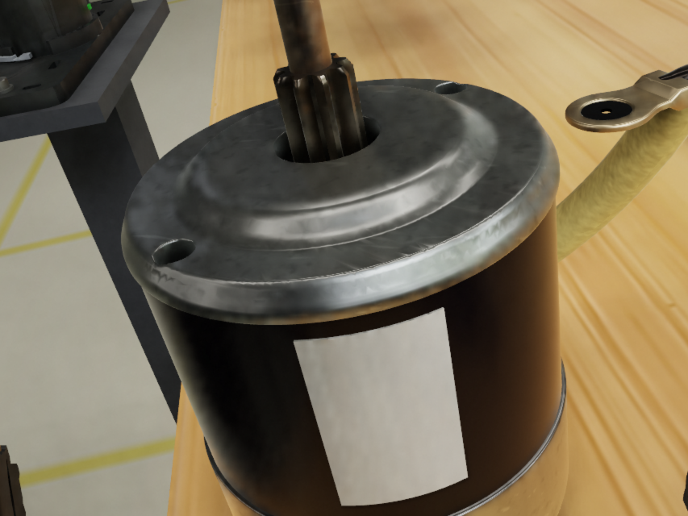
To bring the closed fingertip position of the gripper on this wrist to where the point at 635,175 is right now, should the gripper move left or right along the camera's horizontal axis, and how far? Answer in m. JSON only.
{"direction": "right", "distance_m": 0.057}

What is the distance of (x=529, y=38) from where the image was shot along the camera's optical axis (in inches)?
14.99

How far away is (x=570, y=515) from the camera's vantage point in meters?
0.147

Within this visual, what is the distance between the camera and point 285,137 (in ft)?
0.389

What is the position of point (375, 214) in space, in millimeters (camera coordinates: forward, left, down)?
(95, -4, -6)

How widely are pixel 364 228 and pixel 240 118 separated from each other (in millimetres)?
53

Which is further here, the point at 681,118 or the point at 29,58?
the point at 29,58

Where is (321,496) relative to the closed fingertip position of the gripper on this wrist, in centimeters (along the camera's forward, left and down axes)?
(1.1, 0.5, 0.6)

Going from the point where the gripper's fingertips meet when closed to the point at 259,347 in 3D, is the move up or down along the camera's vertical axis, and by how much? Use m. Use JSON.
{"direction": "up", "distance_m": 0.018}

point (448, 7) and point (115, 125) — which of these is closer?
point (448, 7)

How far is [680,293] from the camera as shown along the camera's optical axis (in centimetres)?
19.6

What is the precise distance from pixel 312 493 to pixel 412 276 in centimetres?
4.2

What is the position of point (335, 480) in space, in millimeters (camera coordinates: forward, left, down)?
(107, 1, 32)

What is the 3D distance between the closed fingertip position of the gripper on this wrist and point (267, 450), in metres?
0.016

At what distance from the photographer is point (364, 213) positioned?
3.76 inches

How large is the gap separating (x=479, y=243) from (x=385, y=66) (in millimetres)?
309

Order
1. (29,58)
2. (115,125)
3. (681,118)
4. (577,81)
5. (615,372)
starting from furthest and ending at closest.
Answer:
(115,125) > (29,58) > (577,81) > (615,372) > (681,118)

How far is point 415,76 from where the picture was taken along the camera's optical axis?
14.39 inches

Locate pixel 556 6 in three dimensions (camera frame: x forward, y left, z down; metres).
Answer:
(0.416, -0.121, -0.144)

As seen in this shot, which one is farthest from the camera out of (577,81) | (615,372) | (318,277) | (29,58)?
(29,58)

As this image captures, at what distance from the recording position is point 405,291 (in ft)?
0.292

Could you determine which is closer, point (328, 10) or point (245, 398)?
point (245, 398)

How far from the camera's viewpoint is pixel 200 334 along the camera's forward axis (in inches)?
3.92

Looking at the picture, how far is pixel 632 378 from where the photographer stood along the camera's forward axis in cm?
17.4

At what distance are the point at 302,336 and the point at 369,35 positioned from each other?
37.1 cm

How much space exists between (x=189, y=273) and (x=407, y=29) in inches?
14.43
